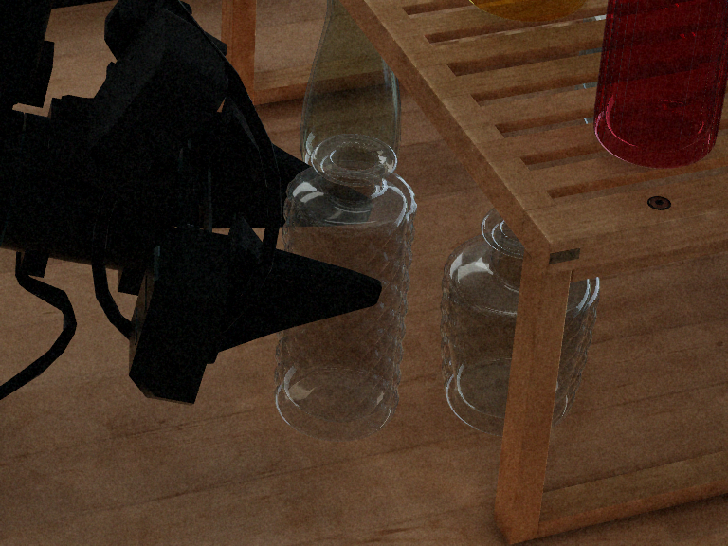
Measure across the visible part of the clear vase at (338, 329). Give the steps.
Real span ≈ 13.8 cm
Edge pixels: (328, 440), (357, 133)
Span in the image = √((357 - 328)² + (440 - 133)²) = 308 px
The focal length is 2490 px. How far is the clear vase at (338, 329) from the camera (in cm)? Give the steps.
Depth = focal length × real span / span in the image = 2490 × 13.8 / 308 = 111.6 cm
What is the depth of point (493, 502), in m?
1.127
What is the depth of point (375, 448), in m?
1.153
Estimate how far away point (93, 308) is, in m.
1.226
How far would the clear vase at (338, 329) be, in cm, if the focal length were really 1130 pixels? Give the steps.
Depth = focal length × real span / span in the image = 1130 × 13.8 / 308 = 50.6 cm
